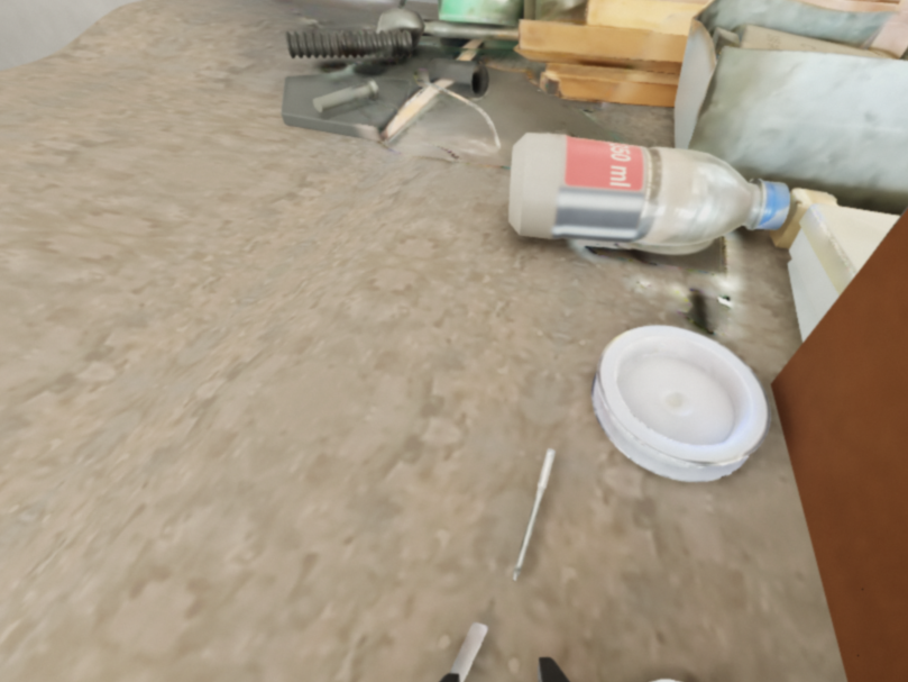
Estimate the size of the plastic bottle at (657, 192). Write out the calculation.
Actual size ~ 16.7 cm
Endpoints: (510, 183), (766, 199)
Size in the image = sqrt((766 - 510)**2 + (199 - 183)**2) = 256 px
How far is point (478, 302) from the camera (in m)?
0.257
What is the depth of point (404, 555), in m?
0.162
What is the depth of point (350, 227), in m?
0.340
